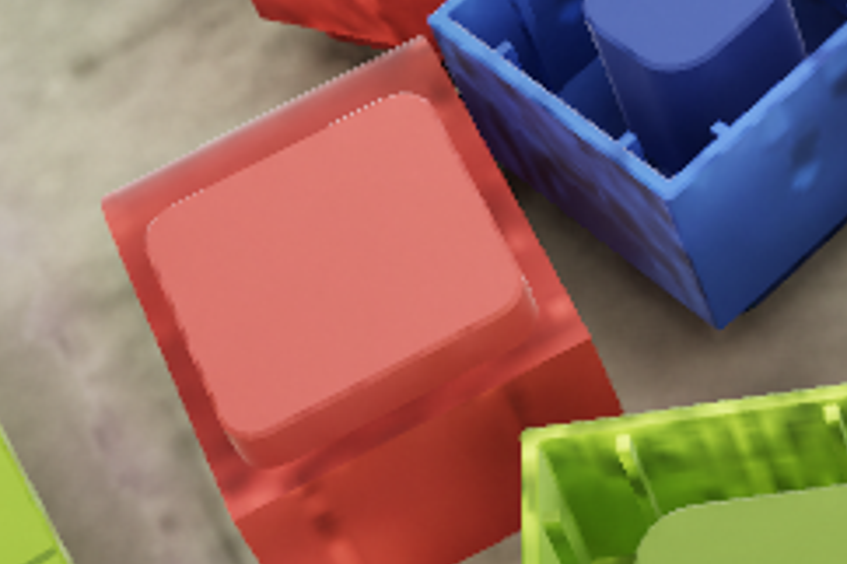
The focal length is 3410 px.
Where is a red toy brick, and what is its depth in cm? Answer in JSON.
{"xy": [348, 401], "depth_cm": 26.8}
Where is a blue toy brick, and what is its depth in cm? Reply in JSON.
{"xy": [719, 22], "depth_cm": 28.3}
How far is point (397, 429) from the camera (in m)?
0.270
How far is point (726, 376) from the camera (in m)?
0.289
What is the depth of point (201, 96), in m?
0.325
